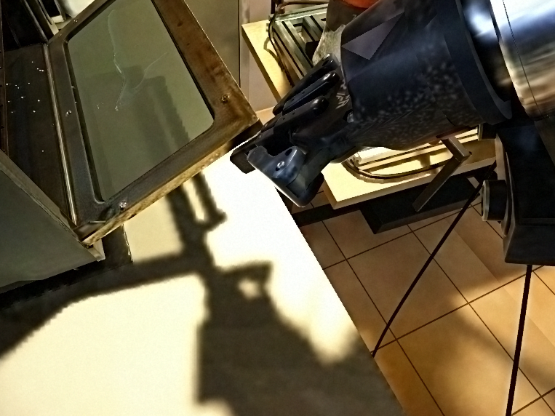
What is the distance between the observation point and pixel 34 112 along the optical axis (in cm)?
33.2

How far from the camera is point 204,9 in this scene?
123.4cm

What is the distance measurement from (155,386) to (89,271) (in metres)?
0.14

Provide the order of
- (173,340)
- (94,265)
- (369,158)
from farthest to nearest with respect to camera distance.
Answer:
(369,158)
(94,265)
(173,340)

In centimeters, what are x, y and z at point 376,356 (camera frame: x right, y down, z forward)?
(36.4, 55.7, 117.2)

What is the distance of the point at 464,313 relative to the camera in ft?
4.25

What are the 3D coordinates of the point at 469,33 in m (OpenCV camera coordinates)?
(0.070, -0.064, 0.122)

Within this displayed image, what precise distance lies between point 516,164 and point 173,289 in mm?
292

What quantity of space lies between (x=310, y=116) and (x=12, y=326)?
13.51 inches

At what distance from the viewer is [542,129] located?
155 mm

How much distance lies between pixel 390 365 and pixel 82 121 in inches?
49.10

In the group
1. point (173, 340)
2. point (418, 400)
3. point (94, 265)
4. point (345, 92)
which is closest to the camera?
point (345, 92)

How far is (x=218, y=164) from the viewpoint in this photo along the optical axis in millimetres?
409

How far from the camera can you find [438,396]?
112.3cm

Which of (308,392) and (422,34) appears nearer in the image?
(422,34)

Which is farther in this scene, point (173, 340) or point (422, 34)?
point (173, 340)

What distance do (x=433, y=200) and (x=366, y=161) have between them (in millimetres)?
836

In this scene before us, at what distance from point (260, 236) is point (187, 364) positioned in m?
0.15

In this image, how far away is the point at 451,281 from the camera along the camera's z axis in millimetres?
1366

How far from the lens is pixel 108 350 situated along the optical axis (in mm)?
276

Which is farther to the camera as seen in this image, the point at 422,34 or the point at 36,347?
the point at 36,347

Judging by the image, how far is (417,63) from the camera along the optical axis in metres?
0.13

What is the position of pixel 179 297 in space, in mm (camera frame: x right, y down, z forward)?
(-104, 94, 310)
